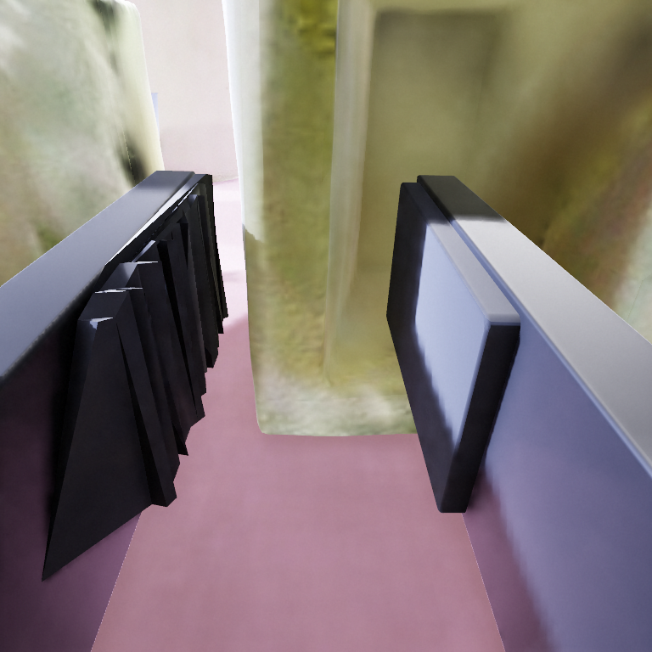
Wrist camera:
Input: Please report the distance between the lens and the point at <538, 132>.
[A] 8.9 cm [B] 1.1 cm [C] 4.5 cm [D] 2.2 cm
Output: A
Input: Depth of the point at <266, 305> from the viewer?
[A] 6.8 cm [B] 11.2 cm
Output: A
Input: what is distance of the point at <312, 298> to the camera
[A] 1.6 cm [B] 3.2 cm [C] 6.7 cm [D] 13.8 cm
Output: C
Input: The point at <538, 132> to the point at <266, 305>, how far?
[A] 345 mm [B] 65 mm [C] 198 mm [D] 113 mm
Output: B
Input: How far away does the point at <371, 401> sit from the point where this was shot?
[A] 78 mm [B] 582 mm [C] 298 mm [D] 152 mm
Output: A
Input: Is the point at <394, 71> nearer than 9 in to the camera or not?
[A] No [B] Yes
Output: B
